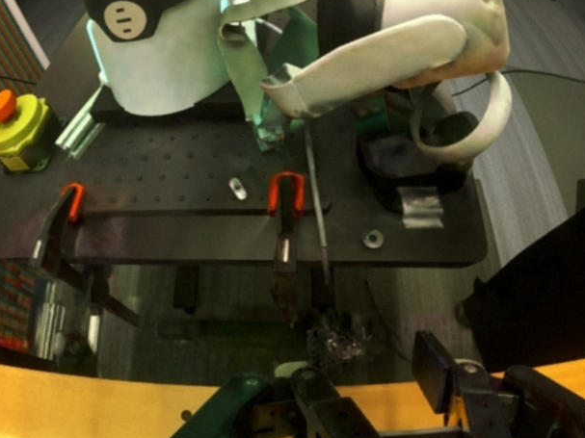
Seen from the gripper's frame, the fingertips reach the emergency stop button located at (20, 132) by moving 0.35 metres left, 0.15 metres up and 0.19 metres forward.
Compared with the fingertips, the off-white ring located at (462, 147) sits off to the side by 0.08 metres right.
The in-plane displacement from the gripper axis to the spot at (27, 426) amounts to 0.28 metres left and 0.12 metres down.
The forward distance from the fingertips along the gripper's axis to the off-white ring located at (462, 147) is 0.10 metres.
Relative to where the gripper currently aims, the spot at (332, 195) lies 0.00 metres left and 0.06 metres up.
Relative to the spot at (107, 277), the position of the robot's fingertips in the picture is lower.
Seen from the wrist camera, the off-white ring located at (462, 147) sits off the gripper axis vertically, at 0.10 metres up.
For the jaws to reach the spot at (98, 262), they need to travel 0.23 metres left, 0.00 metres up and 0.18 metres forward.
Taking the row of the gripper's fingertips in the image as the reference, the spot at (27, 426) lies below it.
